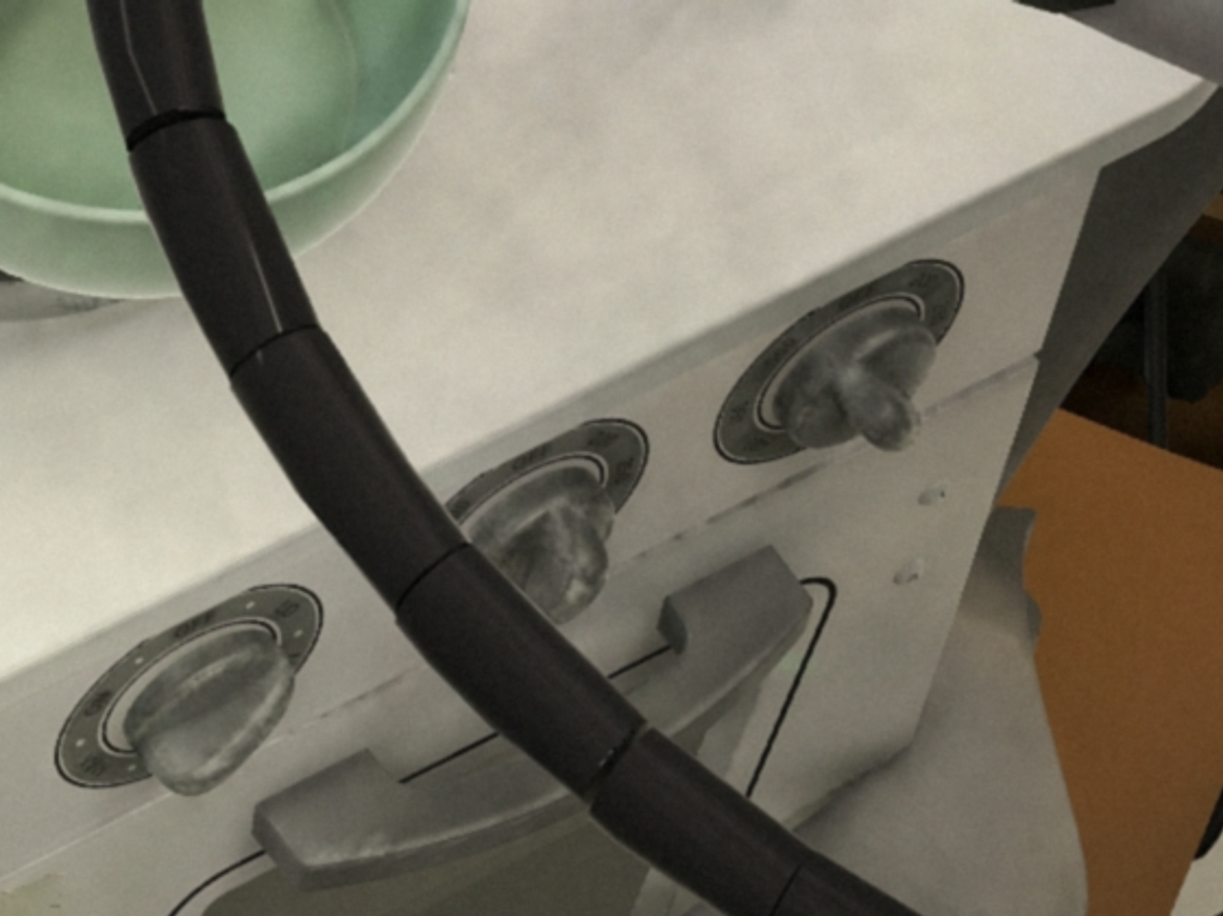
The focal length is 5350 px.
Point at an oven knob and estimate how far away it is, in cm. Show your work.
Pixel: (201, 718)
Opposite edges: (148, 770), (276, 642)
Span in pixels = sqrt((276 - 148)^2 + (770 - 642)^2) = 181 px
True span: about 3.4 cm
Depth = focal length * true span / span in pixels = 5350 * 3.4 / 181 = 100.5 cm
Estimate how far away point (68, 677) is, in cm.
97.0
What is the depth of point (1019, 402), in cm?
112.1
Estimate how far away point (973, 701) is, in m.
1.253
